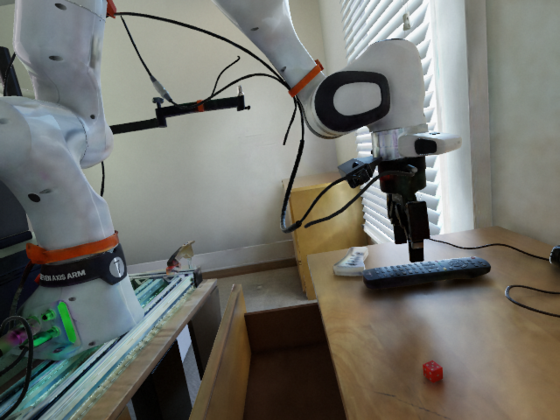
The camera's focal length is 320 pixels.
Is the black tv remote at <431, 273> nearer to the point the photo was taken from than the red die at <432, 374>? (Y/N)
N
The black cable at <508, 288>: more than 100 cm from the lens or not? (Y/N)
N
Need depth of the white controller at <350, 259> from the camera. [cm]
66.7
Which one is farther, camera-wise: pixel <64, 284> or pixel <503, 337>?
pixel <64, 284>
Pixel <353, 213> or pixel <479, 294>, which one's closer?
pixel <479, 294>
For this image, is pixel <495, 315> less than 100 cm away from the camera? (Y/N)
Y
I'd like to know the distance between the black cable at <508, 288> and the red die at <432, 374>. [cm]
22.3
